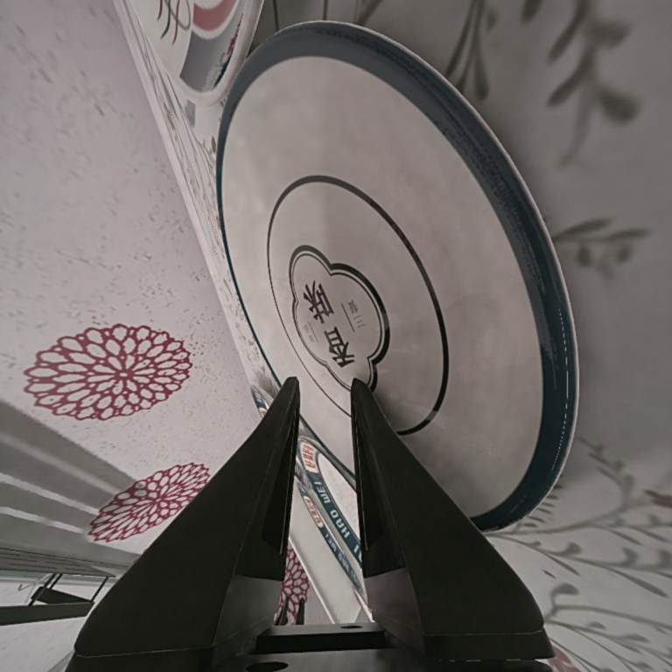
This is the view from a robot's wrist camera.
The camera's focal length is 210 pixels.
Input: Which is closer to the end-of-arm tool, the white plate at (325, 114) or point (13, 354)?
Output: white plate at (325, 114)
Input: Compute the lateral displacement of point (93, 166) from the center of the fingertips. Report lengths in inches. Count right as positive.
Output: -9.1
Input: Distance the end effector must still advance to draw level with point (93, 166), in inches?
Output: 8.2
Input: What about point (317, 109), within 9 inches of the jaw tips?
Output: yes
